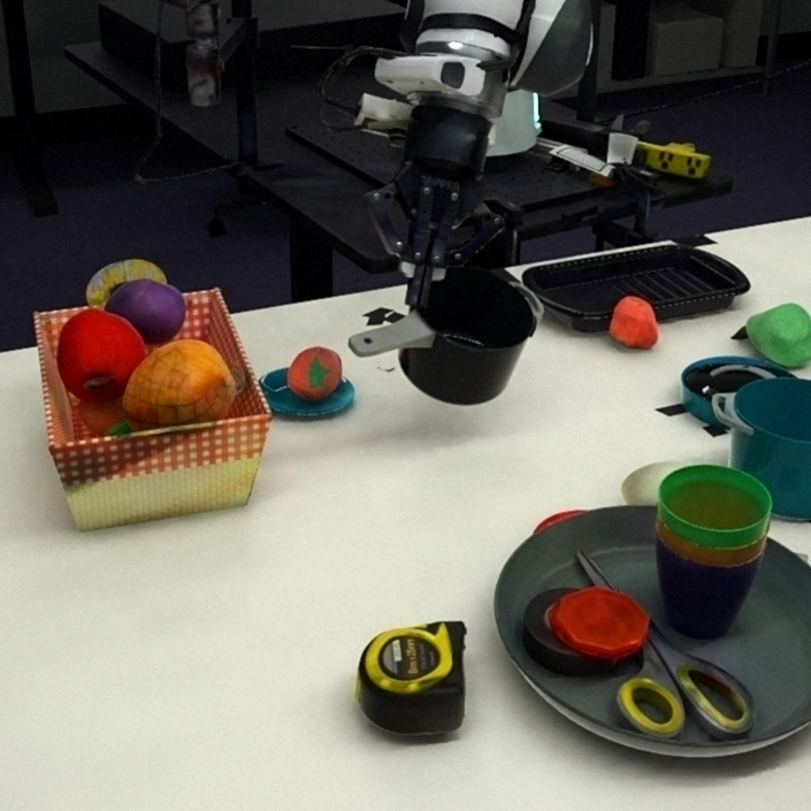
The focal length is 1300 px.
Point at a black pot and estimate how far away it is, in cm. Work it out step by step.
Location: (484, 358)
Endpoints: (415, 387), (475, 266)
Apparent size = sqrt((475 - 415)^2 + (387 - 266)^2) = 135 px
Actual size: about 12.9 cm
Depth = focal length * actual size / apparent size = 1300 * 12.9 / 135 = 124.2 cm
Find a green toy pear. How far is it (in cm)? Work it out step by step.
Location: (785, 328)
Endpoints: (767, 357), (795, 303)
Apparent size = sqrt((795 - 767)^2 + (357 - 303)^2) = 61 px
Actual size: about 6.2 cm
Depth = focal length * actual size / apparent size = 1300 * 6.2 / 61 = 132.1 cm
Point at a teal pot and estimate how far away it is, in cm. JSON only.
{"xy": [779, 415], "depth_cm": 117.3}
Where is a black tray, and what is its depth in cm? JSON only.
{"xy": [570, 290], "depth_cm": 153.1}
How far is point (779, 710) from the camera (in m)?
0.881
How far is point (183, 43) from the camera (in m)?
2.177
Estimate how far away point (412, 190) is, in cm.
115.0
